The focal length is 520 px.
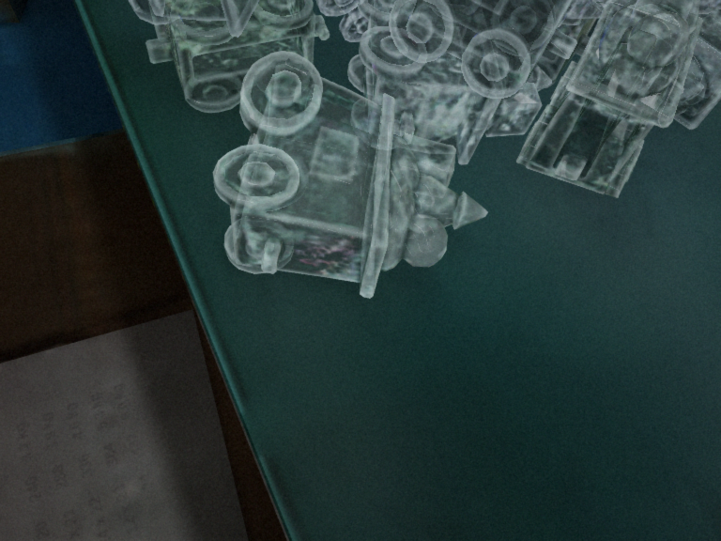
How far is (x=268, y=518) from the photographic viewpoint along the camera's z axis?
0.580 meters

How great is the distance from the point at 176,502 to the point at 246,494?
7.6 cm

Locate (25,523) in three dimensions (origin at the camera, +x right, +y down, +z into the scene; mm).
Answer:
(-354, 268, 546)

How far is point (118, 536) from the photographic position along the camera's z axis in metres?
0.551

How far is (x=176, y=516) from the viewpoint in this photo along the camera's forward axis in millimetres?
567

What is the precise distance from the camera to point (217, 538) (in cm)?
56.1

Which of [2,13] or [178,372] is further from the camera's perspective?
[2,13]

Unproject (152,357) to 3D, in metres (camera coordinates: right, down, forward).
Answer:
(-0.263, 0.110, 0.653)

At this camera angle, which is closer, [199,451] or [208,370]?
[199,451]

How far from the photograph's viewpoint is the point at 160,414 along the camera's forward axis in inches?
24.36

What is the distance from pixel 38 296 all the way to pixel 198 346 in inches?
7.41

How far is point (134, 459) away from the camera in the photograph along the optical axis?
0.590 metres

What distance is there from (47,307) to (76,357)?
7.9cm

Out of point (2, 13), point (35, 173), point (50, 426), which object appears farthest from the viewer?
point (2, 13)

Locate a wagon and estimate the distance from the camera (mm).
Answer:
(598, 89), 151 mm

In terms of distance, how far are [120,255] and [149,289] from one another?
0.293ft

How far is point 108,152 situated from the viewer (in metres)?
0.457

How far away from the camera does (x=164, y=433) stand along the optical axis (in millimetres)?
609
